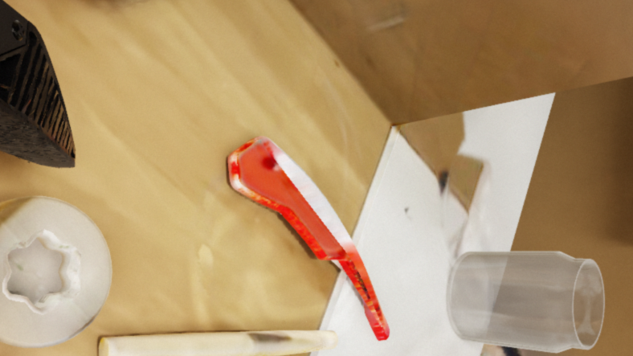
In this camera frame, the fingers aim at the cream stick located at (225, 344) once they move down.
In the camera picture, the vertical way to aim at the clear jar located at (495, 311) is down.
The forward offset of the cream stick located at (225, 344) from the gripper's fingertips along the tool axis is 9.6 cm.
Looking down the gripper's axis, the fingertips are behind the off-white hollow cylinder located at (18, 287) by 0.9 cm.
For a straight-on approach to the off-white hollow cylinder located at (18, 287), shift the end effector 2.3 cm left and 0.6 cm down.
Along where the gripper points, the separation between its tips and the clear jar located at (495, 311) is 24.5 cm.
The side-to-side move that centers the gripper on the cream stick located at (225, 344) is 3.9 cm right.
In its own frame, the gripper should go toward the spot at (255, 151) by 5.2 cm right and 6.9 cm up.
